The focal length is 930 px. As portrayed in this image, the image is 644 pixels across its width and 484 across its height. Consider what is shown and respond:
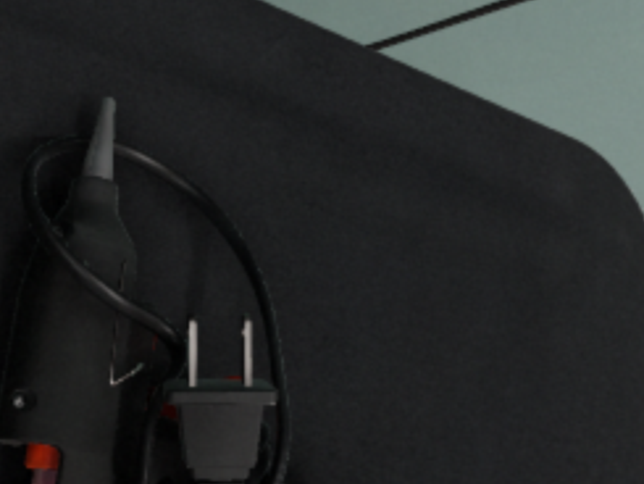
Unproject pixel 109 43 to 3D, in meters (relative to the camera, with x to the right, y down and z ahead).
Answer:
(-0.062, -0.058, 0.266)

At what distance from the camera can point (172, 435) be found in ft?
0.751

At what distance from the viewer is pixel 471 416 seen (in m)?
0.347

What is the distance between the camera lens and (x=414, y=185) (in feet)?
1.145

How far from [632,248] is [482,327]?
0.112 metres

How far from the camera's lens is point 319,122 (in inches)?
12.63

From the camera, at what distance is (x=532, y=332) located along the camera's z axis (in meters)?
0.379

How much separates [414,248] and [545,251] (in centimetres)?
7.6

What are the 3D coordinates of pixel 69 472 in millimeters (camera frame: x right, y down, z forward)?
(-58, 53, 211)

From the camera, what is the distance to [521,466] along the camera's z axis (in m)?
0.360

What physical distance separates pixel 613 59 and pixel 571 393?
27.87 inches

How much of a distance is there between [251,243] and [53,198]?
0.069 metres

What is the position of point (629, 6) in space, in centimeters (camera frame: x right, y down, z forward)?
(27.4, -21.6, 91.6)

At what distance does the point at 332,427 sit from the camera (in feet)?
0.989

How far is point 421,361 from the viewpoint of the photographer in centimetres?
33.5

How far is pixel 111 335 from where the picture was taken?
22.4 centimetres
